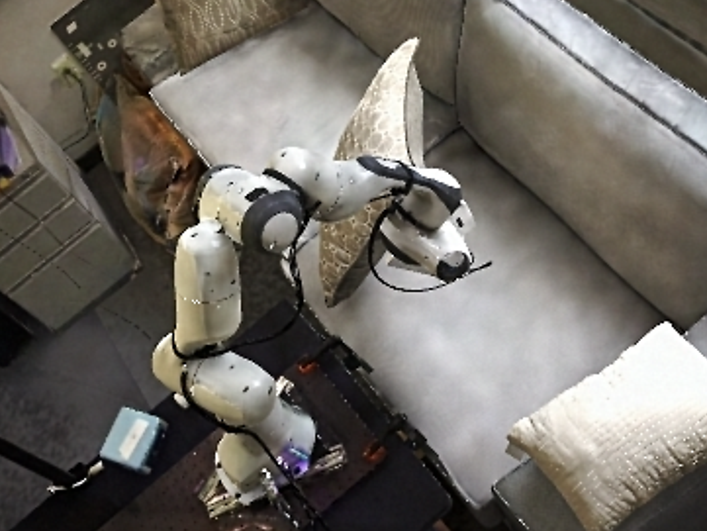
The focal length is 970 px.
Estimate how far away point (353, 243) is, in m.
2.307
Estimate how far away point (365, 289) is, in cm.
253.4
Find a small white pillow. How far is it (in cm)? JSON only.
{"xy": [602, 447], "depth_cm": 188.8}
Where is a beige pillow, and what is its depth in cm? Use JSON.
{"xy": [200, 4], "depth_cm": 305.6}
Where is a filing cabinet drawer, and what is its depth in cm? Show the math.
Position in the image: (55, 300)
Edge pixels: (30, 311), (118, 243)
Span in pixels = √((118 - 30)² + (311 - 243)²) = 111 px
Real span ≈ 37.3 cm
Depth = focal length · real span / span in pixels = 970 · 37.3 / 111 = 326.0 cm
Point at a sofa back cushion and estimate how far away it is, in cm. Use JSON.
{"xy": [657, 177], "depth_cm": 204.5}
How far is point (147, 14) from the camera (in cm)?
335.4
